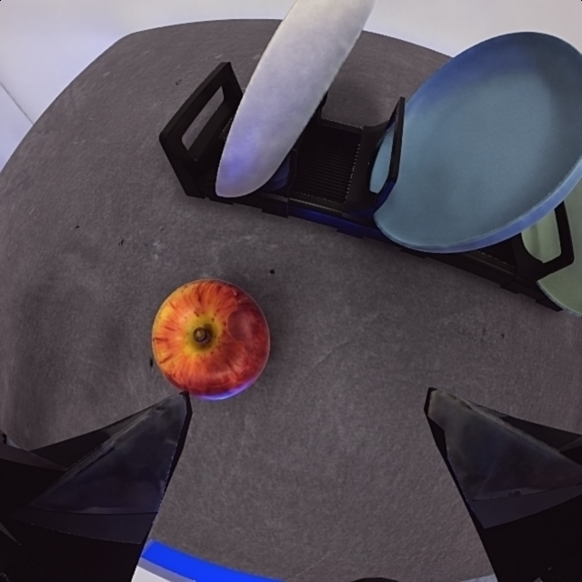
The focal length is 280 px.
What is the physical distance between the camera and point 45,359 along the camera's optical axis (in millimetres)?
197

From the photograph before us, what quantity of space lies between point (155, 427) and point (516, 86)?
0.917ft

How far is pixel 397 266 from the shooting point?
0.221m

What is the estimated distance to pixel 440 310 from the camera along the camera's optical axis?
0.211 metres

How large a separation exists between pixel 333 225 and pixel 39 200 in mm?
367

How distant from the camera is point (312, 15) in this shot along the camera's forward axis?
0.065m

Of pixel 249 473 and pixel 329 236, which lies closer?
pixel 249 473

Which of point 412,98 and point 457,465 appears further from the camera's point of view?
point 412,98

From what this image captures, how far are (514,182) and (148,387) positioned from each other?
0.939 feet

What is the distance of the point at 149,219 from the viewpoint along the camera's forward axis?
0.772 ft

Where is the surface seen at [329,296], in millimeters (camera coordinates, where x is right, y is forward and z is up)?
(29, 214, -4)

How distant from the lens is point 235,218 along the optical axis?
0.766 ft

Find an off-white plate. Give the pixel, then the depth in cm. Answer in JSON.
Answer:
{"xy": [260, 123], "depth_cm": 9.6}

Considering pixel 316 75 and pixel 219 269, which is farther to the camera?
pixel 219 269

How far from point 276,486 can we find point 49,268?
302 millimetres

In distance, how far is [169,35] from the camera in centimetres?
36.5

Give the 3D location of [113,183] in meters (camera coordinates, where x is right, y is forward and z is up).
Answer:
(-0.193, 0.250, 0.117)

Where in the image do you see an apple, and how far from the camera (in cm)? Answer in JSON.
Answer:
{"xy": [219, 319], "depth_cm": 14.7}

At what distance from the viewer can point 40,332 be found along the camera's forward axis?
205 millimetres
